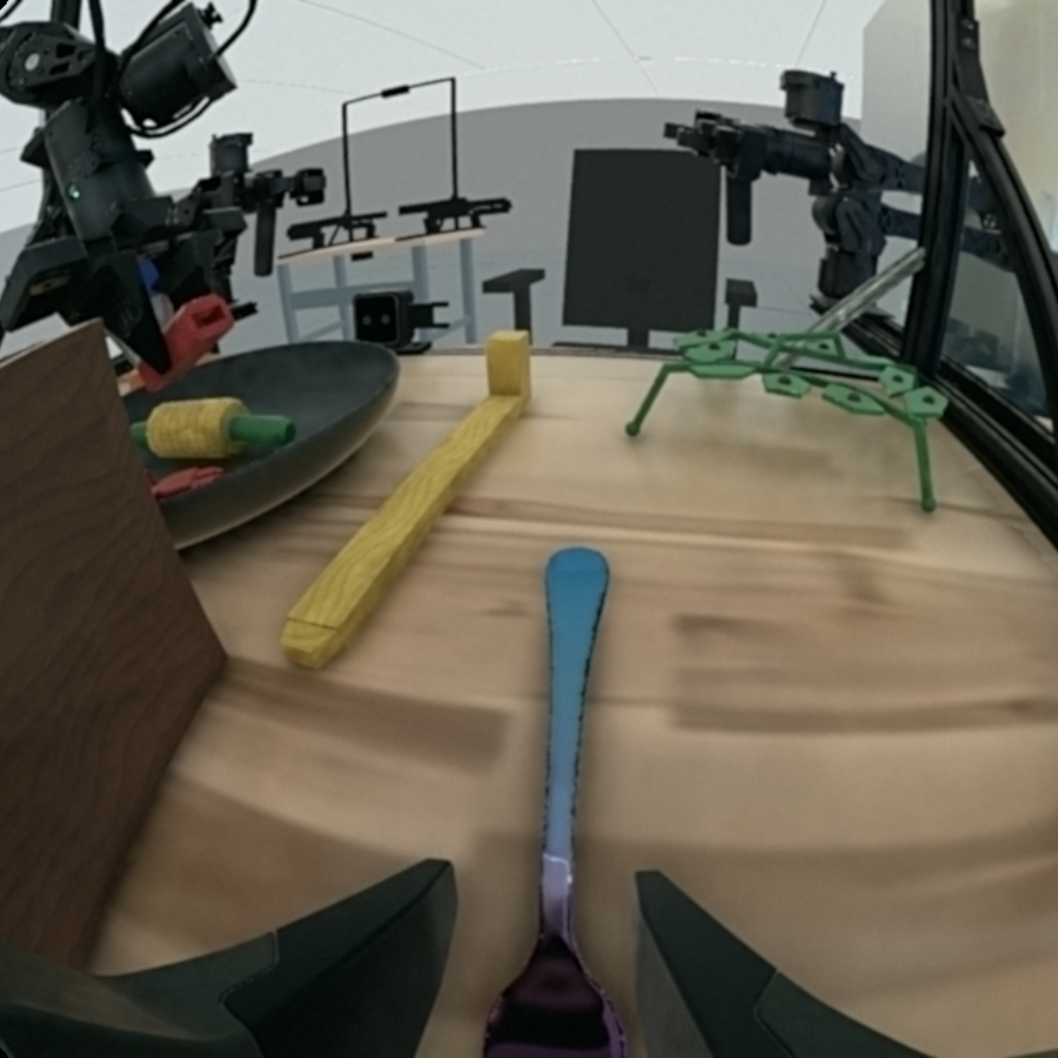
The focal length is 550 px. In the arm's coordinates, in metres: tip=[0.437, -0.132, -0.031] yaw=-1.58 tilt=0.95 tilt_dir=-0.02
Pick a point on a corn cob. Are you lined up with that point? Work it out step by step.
Corn cob: pixel (204, 440)
Going straight down, the gripper lands at: (547, 917)
Error right in the image: about -0.196 m
Error up in the image: about 0.188 m
Image right, in the arm's axes = (cos(yaw), sin(yaw)) = (cos(-1.58), sin(-1.58)) = (-0.009, -1.000)
Image up, in the arm's axes = (-sin(yaw), cos(yaw)) = (1.000, -0.009)
Move = error right * image right + error up * image up = -0.196 * (-0.009, -1.000) + 0.188 * (1.000, -0.009) = (0.190, 0.194) m
Target = tip + move = (0.437, -0.132) + (0.190, 0.194) = (0.627, 0.062) m
Distance to move = sqrt(0.190^2 + 0.194^2) = 0.272 m
Lined up (within 0.02 m)? 0.272 >= 0.02, so no
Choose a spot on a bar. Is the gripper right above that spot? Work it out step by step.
Bar: pixel (303, 638)
Going straight down, the gripper lands at: (547, 917)
Error right in the image: about -0.076 m
Error up in the image: about 0.070 m
Image right, in the arm's axes = (cos(yaw), sin(yaw)) = (cos(-1.58), sin(-1.58)) = (-0.009, -1.000)
Image up, in the arm's axes = (-sin(yaw), cos(yaw)) = (1.000, -0.009)
Move = error right * image right + error up * image up = -0.076 * (-0.009, -1.000) + 0.070 * (1.000, -0.009) = (0.071, 0.075) m
Target = tip + move = (0.437, -0.132) + (0.071, 0.075) = (0.508, -0.057) m
Distance to move = sqrt(0.071^2 + 0.075^2) = 0.103 m
Lined up (within 0.02 m)? 0.103 >= 0.02, so no
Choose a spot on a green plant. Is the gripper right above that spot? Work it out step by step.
Green plant: pixel (872, 405)
Going straight down, the gripper lands at: (547, 917)
Error right in the image: about 0.127 m
Error up in the image: about 0.182 m
Image right, in the arm's axes = (cos(yaw), sin(yaw)) = (cos(-1.58), sin(-1.58)) = (-0.009, -1.000)
Image up, in the arm's axes = (-sin(yaw), cos(yaw)) = (1.000, -0.009)
Move = error right * image right + error up * image up = 0.127 * (-0.009, -1.000) + 0.182 * (1.000, -0.009) = (0.181, -0.129) m
Target = tip + move = (0.437, -0.132) + (0.181, -0.129) = (0.618, -0.261) m
Distance to move = sqrt(0.181^2 + (-0.129)^2) = 0.222 m
Lined up (within 0.02 m)? 0.222 >= 0.02, so no
